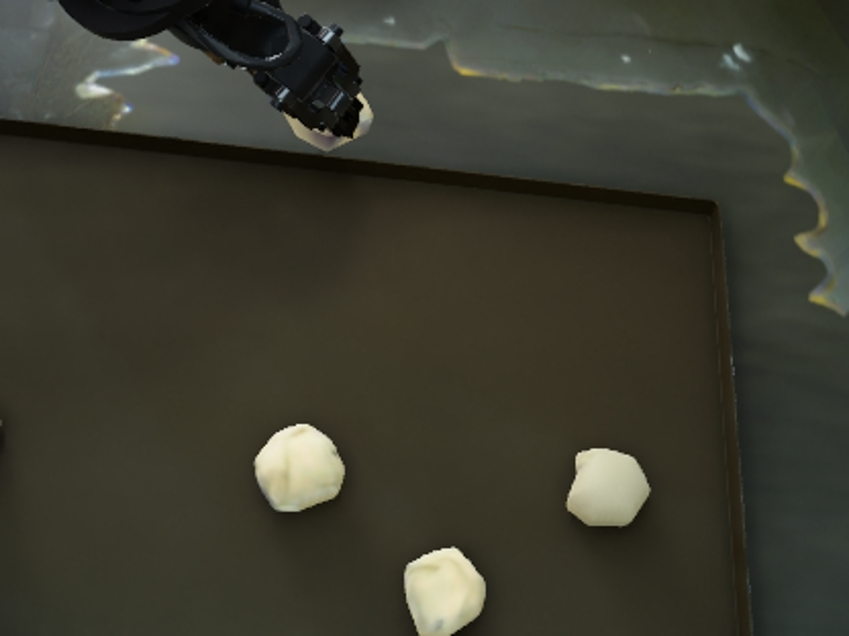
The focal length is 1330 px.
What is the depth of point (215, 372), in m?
0.680
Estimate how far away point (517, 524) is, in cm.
65.7
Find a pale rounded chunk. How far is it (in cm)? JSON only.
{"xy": [435, 586], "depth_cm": 60.7}
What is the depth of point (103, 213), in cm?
72.4
